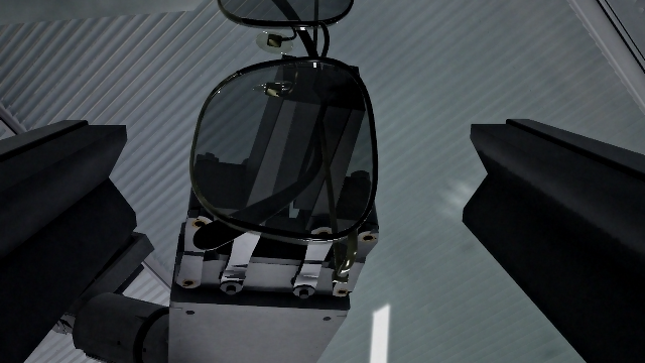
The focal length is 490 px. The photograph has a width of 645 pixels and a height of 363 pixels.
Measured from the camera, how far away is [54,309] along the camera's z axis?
6.7 centimetres

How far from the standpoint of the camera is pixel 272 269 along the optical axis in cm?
22.9

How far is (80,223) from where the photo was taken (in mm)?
81

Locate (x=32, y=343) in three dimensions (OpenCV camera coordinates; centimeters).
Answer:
(-3.6, 2.0, 6.1)

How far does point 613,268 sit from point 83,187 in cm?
8.0

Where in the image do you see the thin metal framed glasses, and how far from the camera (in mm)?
(262, 126), 127 mm

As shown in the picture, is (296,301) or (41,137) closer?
(41,137)

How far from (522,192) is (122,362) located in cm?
49.6

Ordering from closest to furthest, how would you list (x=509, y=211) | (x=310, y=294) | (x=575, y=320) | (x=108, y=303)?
(x=575, y=320) → (x=509, y=211) → (x=310, y=294) → (x=108, y=303)

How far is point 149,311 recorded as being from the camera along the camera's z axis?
496mm

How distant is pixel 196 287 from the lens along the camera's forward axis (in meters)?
0.238

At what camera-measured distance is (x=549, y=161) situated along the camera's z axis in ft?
0.227

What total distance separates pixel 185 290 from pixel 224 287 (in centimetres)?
2.2

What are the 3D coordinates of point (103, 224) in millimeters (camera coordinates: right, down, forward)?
(-39, 8, 87)

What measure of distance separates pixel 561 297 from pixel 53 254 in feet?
0.236

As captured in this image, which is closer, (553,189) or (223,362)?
(553,189)

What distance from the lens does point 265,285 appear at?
24.1 cm

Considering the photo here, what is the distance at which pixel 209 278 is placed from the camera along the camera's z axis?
0.232 m
